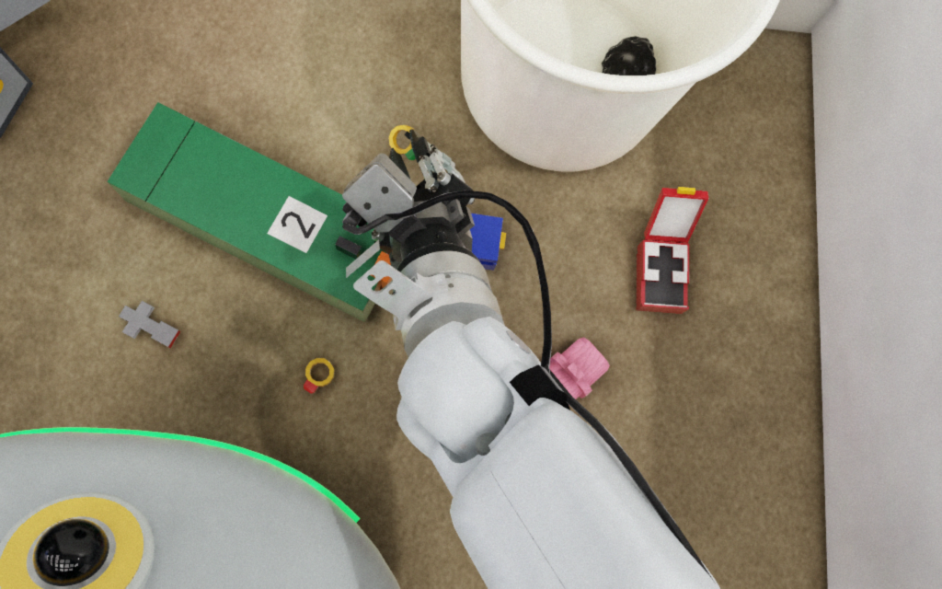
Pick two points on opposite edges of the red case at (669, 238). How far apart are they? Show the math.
Actual size ≈ 12.4 cm
Edges: (656, 311), (679, 186)
Apparent size = sqrt((679 - 656)^2 + (311 - 186)^2) = 127 px
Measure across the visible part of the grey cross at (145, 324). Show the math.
Actual size ≈ 5.7 cm
Edges: (122, 310), (174, 341)
Apparent size = sqrt((174 - 122)^2 + (341 - 310)^2) = 61 px
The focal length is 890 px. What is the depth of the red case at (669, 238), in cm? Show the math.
Depth = focal length * actual size / apparent size = 890 * 12.4 / 127 = 86.9 cm
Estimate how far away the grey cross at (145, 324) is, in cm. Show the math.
Depth = focal length * actual size / apparent size = 890 * 5.7 / 61 = 83.2 cm
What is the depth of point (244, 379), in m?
0.834
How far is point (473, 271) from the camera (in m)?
0.656
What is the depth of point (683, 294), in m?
0.866
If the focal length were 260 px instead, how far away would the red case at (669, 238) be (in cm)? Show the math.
Depth = focal length * actual size / apparent size = 260 * 12.4 / 127 = 25.4 cm
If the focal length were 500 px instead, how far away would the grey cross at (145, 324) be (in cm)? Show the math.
Depth = focal length * actual size / apparent size = 500 * 5.7 / 61 = 46.7 cm
